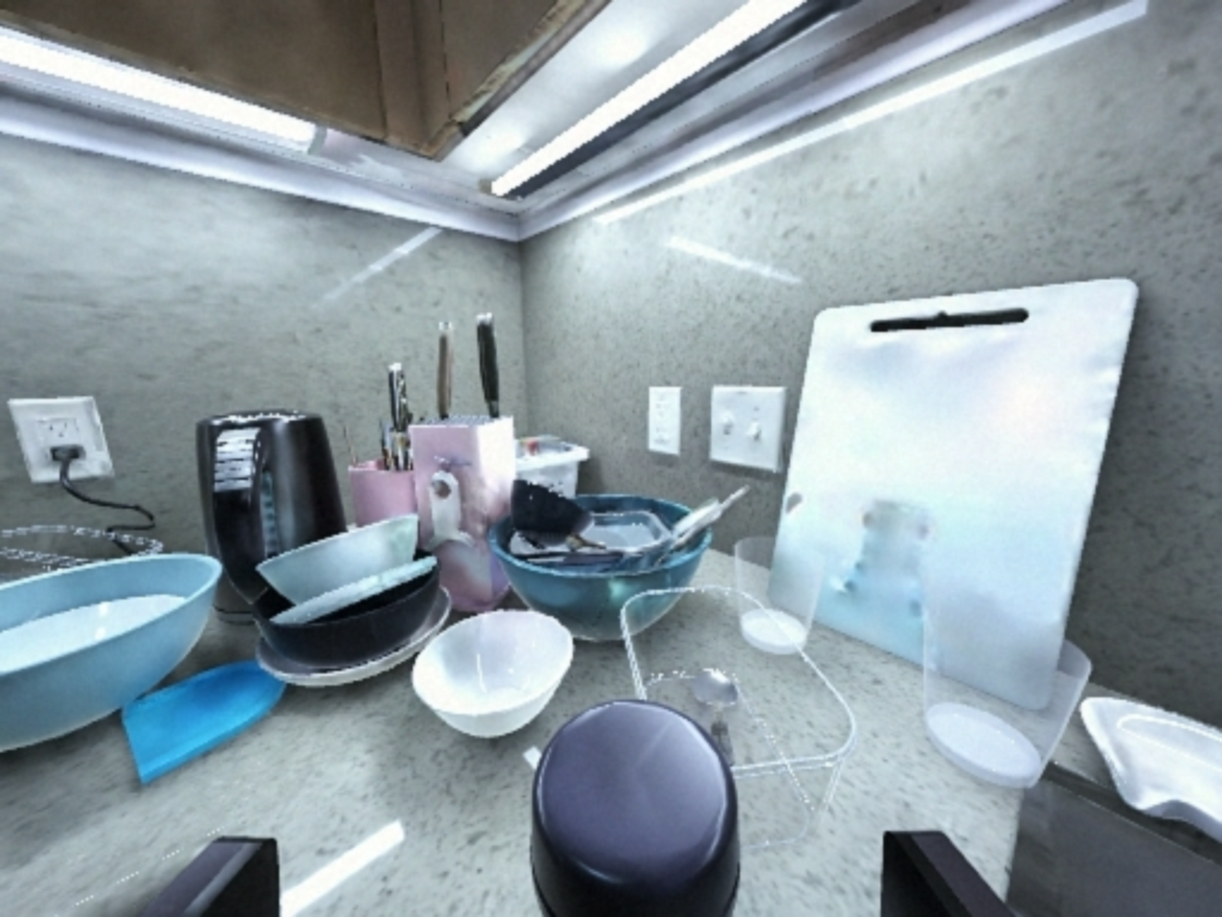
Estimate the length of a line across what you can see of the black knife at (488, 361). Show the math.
Actual span ≈ 12.9 cm
Endpoints: (483, 313), (494, 417)
Span in pixels = √((494 − 483)² + (417 − 313)²) = 105 px
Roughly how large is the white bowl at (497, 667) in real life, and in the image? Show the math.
Actual span ≈ 12.6 cm
Endpoints: (444, 718), (546, 616)
Span in pixels = √((546 − 444)² + (718 − 616)²) = 144 px
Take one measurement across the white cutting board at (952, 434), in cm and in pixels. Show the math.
Actual span ≈ 36.8 cm
Endpoints: (911, 663), (978, 293)
Span in pixels = √((978 − 911)² + (663 − 293)²) = 376 px
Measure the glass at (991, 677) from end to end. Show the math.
Actual span ≈ 12.3 cm
Endpoints: (953, 763), (1019, 618)
Span in pixels = √((1019 − 953)² + (763 − 618)²) = 159 px
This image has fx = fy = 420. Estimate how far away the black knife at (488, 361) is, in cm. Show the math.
Depth = focal length × actual span ÷ span in pixels = 420 × 12.9 ÷ 105 = 51.6 cm
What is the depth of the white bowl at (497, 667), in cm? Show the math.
Depth = focal length × actual span ÷ span in pixels = 420 × 12.6 ÷ 144 = 36.8 cm
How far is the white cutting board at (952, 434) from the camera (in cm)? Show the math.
Depth = focal length × actual span ÷ span in pixels = 420 × 36.8 ÷ 376 = 41.1 cm
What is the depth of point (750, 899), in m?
0.24
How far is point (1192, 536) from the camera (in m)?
0.34
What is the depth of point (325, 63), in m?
0.49
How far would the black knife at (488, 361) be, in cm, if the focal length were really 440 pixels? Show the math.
Depth = focal length × actual span ÷ span in pixels = 440 × 12.9 ÷ 105 = 54.1 cm
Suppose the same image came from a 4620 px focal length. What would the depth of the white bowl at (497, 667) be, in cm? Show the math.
Depth = focal length × actual span ÷ span in pixels = 4620 × 12.6 ÷ 144 = 404.2 cm
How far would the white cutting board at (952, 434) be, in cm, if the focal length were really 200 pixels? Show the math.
Depth = focal length × actual span ÷ span in pixels = 200 × 36.8 ÷ 376 = 19.6 cm
